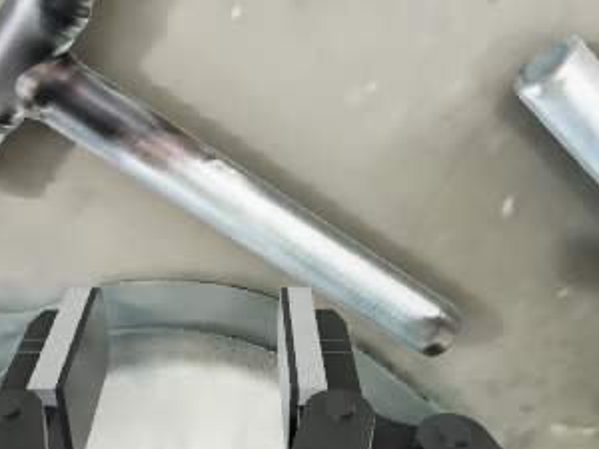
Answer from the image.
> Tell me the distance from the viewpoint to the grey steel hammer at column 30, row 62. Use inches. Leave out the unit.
9.9
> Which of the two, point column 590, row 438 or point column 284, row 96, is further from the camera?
point column 590, row 438
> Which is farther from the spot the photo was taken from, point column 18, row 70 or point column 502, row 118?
point column 502, row 118
